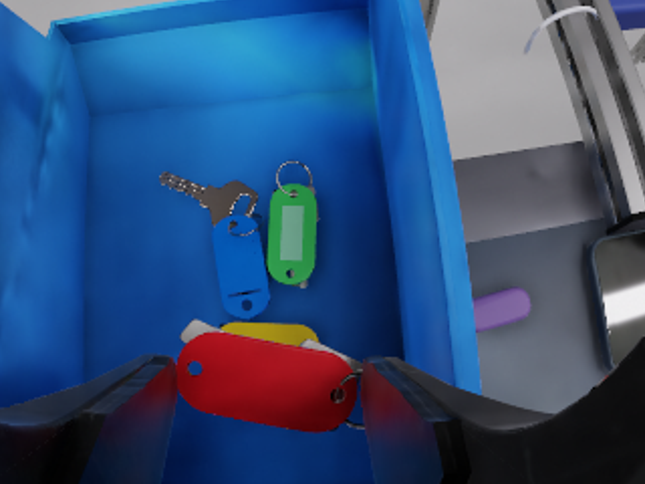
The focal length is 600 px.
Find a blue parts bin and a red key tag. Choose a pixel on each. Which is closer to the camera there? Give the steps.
Blue parts bin: at (85, 212), depth ≈ 30.1 cm
Red key tag: at (321, 396), depth ≈ 14.8 cm
Depths: 14.8 < 30.1
Closer to the camera: red key tag
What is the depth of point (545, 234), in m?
0.266
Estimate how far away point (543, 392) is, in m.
0.242
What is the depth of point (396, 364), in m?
0.135
